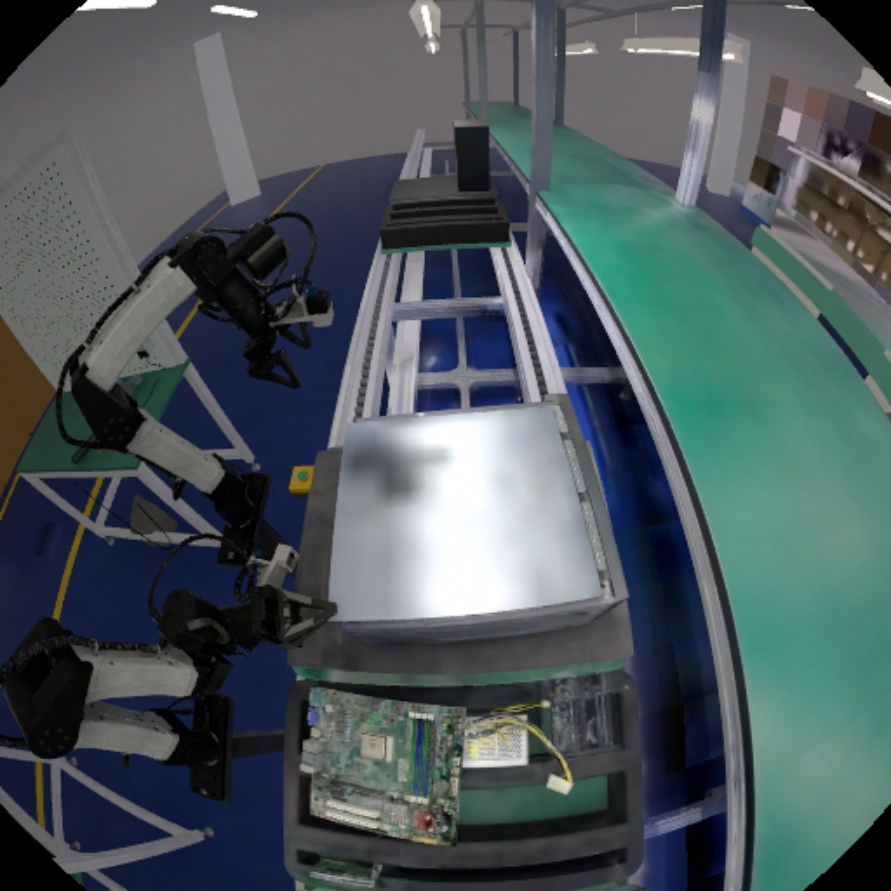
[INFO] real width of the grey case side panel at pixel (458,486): 35.4 cm
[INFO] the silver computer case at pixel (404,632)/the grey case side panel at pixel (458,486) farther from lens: The grey case side panel
